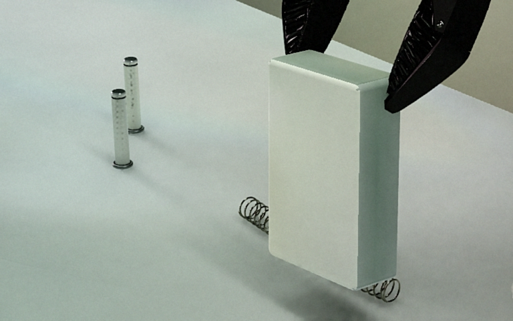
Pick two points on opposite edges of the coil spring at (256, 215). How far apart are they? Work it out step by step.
Real size ≈ 1.6 cm
Endpoints: (251, 223), (264, 204)
Size in pixels = √((264 − 251)² + (223 − 204)²) = 23 px
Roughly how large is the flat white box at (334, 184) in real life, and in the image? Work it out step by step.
Real size ≈ 13.0 cm
Endpoints: (334, 57), (334, 282)
Size in pixels = 282 − 57 = 225 px
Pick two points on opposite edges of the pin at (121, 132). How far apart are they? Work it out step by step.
Real size ≈ 5.9 cm
Endpoints: (121, 89), (122, 169)
Size in pixels = √((122 − 121)² + (169 − 89)²) = 80 px
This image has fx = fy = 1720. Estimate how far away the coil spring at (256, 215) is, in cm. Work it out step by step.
Distance = focal length × real size / size in pixels = 1720 × 1.6 / 23 = 119.7 cm
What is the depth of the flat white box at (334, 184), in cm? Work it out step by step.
Distance = focal length × real size / size in pixels = 1720 × 13.0 / 225 = 99.4 cm
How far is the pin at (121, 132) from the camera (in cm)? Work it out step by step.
Distance = focal length × real size / size in pixels = 1720 × 5.9 / 80 = 126.8 cm
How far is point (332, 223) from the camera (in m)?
0.98
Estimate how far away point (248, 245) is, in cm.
111.9
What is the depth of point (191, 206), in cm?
117.7
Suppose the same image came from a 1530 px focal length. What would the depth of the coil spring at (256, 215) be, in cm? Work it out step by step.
Distance = focal length × real size / size in pixels = 1530 × 1.6 / 23 = 106.4 cm
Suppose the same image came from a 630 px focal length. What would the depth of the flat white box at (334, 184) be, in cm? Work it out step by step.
Distance = focal length × real size / size in pixels = 630 × 13.0 / 225 = 36.4 cm
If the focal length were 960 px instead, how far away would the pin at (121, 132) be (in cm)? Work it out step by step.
Distance = focal length × real size / size in pixels = 960 × 5.9 / 80 = 70.8 cm
